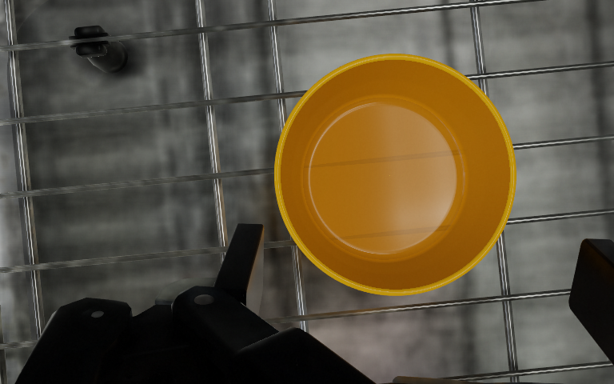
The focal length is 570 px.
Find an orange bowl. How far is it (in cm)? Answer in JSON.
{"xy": [421, 198], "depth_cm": 20.3}
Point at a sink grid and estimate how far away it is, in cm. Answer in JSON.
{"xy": [111, 62], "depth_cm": 22.0}
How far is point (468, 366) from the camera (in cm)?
23.2
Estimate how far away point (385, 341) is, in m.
0.232
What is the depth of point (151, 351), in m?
0.104
